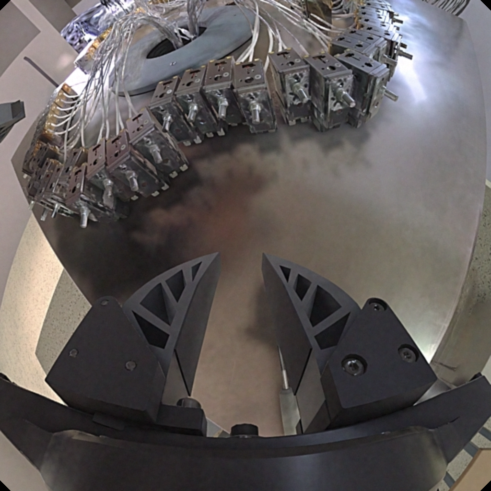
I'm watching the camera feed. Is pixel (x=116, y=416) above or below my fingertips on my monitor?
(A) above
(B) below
B
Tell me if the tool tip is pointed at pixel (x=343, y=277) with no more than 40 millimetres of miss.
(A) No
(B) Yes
A
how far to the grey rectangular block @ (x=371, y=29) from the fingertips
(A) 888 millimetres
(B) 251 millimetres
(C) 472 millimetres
B
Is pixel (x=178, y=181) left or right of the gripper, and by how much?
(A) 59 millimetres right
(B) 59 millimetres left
B
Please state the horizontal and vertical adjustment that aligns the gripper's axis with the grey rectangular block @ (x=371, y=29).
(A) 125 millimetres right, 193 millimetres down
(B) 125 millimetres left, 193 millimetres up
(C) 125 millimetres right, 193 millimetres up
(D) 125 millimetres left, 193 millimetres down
C
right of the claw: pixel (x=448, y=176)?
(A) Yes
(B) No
A
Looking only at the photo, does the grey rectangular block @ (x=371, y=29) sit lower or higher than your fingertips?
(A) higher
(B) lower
A
